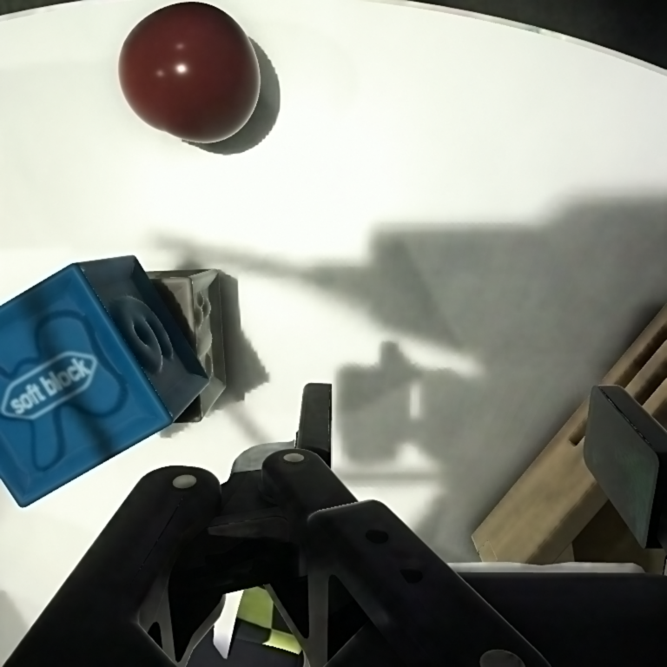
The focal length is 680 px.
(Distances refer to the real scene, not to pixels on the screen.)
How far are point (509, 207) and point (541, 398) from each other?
86mm

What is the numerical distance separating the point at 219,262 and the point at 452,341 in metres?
0.11

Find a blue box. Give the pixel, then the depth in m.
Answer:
(56, 406), 0.198 m

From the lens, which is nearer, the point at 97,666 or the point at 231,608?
the point at 97,666

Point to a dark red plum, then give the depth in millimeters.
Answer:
[182, 93], 234 millimeters

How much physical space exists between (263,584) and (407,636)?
0.05 m

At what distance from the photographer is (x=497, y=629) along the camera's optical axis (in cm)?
7.8

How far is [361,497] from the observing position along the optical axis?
0.31 m

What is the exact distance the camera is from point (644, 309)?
29.6 centimetres

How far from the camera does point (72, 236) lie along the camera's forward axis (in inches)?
11.67

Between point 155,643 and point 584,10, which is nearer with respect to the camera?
point 155,643

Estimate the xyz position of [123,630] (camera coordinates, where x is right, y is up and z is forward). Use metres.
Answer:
(-0.026, -0.036, 0.083)

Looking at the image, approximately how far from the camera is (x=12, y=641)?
0.33m

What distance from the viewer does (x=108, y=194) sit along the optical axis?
0.962ft

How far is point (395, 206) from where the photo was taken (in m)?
0.29

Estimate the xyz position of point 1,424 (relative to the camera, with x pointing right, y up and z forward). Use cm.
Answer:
(-9.8, -2.7, 20.0)

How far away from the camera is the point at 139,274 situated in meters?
0.24

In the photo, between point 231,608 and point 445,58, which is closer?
point 231,608

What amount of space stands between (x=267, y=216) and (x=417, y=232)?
6.5 cm
